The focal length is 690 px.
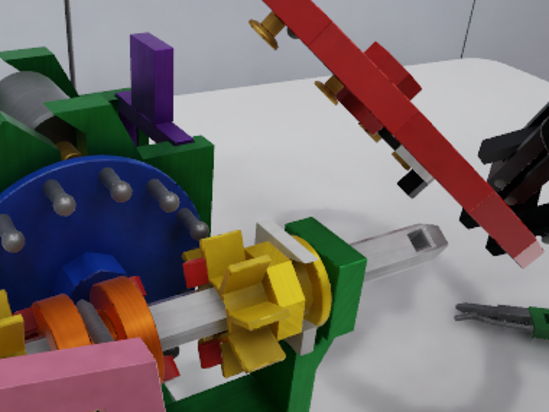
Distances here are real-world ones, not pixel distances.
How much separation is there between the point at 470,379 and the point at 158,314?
19.1 centimetres

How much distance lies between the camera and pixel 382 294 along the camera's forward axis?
35.7 centimetres

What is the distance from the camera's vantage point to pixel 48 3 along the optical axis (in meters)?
0.497

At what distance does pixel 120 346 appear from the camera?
0.131m

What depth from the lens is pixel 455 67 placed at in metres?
0.702

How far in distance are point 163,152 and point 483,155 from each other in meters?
0.150

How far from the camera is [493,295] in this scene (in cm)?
36.5

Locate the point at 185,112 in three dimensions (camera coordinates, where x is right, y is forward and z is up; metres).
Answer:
(-0.072, 0.551, 0.074)

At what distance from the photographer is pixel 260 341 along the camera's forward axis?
169 mm

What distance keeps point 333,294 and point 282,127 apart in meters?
0.369

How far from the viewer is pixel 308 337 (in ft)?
0.589

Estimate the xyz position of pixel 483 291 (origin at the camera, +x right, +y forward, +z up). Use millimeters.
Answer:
(107, 368, -45)

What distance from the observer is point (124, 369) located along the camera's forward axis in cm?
12.7

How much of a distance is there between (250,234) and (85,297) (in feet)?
0.761
